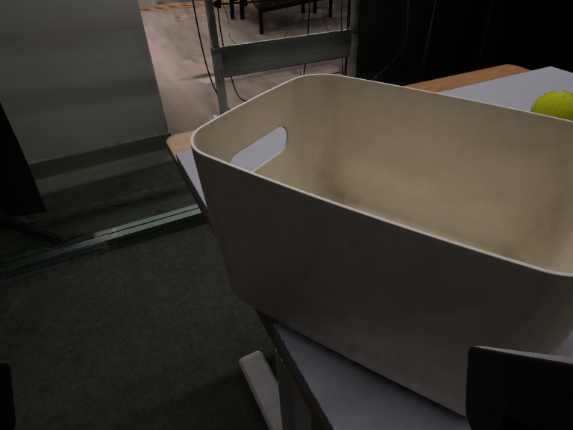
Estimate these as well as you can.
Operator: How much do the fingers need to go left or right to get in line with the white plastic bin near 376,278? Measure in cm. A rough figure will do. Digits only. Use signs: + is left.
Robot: -5
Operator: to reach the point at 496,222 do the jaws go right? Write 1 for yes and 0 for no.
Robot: 1
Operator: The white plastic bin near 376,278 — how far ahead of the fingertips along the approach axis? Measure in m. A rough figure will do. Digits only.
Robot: 0.14
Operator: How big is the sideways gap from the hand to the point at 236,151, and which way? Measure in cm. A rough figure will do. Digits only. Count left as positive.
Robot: 5
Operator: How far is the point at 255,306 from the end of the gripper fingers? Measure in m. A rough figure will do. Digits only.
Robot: 0.25
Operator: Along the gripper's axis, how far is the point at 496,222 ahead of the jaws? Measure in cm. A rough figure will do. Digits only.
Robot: 28
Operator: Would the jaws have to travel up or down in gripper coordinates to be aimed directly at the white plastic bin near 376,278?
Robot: down
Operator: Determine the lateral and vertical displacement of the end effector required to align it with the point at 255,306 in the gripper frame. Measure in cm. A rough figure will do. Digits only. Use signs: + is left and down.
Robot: [3, 7]
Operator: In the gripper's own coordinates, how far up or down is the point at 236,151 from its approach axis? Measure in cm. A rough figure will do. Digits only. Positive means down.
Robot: -5
